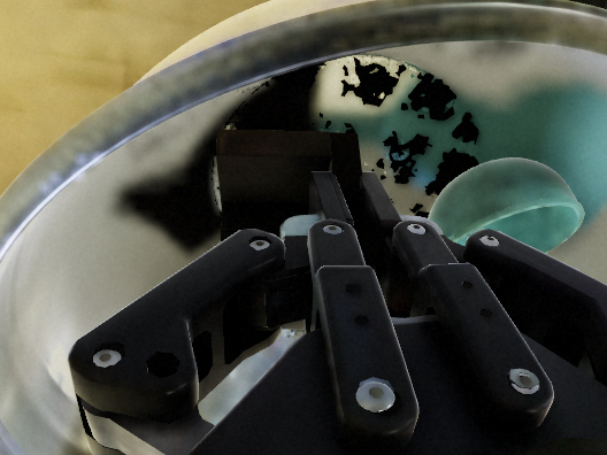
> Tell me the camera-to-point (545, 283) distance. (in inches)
4.5 in
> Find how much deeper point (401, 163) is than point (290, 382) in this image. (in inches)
6.2 in
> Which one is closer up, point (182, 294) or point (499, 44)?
point (182, 294)
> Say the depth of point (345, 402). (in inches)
2.9 in
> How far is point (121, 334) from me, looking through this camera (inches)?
3.4 in
